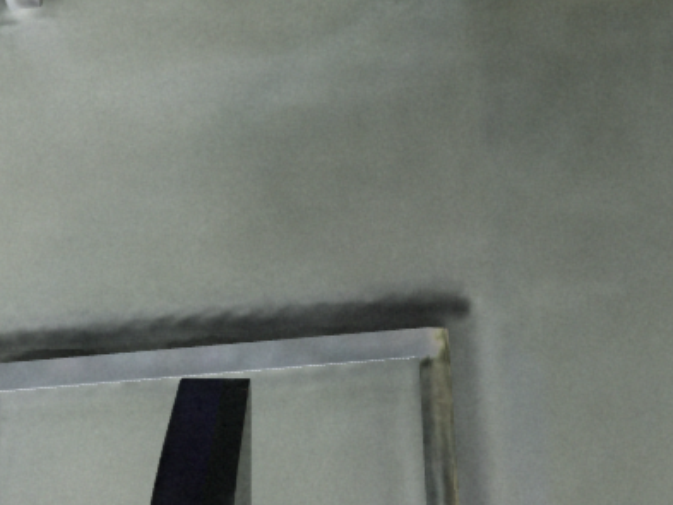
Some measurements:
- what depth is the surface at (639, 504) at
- 9 in
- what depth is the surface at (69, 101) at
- 12 in
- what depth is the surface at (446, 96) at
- 11 in
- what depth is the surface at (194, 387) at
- 6 in
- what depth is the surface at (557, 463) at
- 9 in
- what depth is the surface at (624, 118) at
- 11 in
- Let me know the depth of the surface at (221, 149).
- 11 in
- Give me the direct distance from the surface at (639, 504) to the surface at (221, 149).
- 4 in
